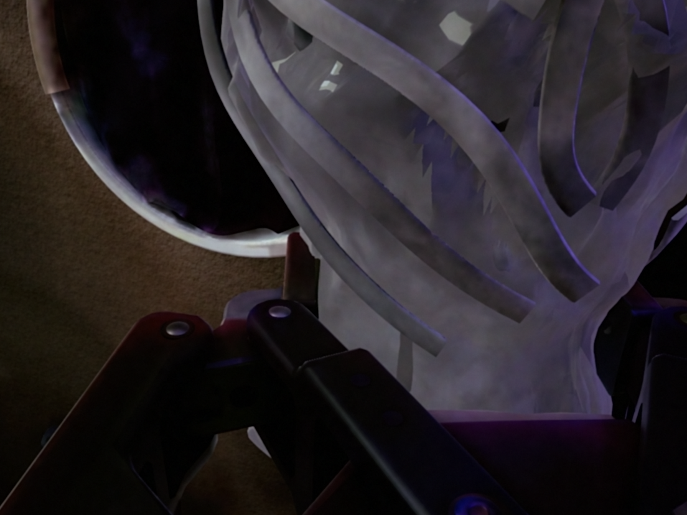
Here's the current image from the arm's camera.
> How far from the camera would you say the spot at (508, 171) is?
approximately 9.8 cm
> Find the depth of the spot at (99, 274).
approximately 120.7 cm
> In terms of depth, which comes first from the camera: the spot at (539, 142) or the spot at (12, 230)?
the spot at (539, 142)
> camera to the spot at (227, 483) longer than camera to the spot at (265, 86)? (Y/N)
Y
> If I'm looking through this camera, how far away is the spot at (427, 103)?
approximately 9.6 cm
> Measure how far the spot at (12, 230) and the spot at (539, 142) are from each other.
approximately 130.5 cm
